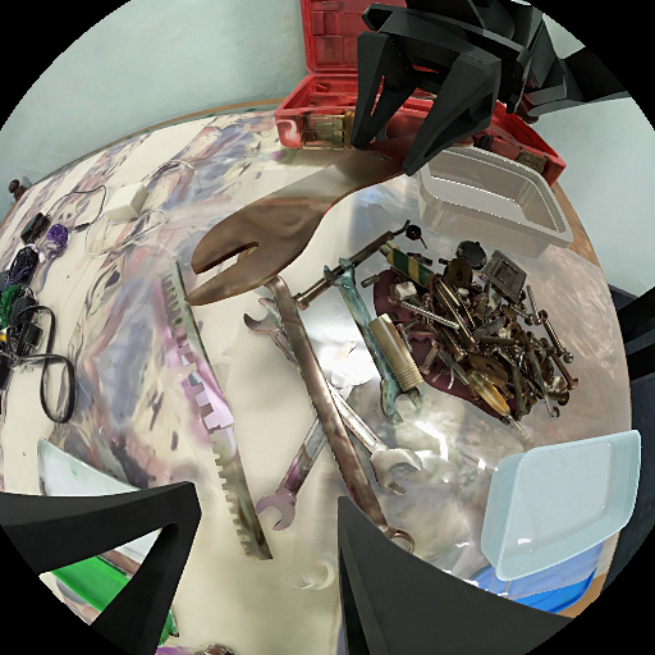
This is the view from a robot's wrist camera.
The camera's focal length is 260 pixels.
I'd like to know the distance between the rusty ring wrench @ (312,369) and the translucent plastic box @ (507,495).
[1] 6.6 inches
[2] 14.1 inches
1
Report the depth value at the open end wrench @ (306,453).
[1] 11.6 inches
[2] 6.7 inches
2
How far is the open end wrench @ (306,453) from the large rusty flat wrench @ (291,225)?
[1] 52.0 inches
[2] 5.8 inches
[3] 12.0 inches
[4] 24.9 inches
2
